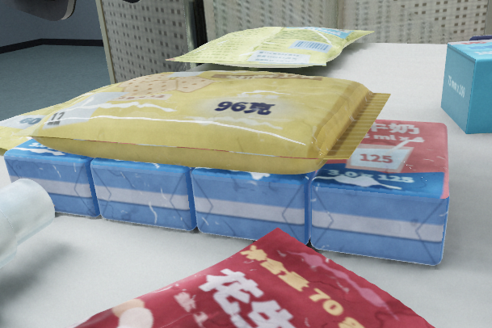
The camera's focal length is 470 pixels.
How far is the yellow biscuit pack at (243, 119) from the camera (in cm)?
21.1
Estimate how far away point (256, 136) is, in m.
0.177
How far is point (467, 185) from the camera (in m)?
0.230
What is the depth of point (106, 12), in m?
1.025
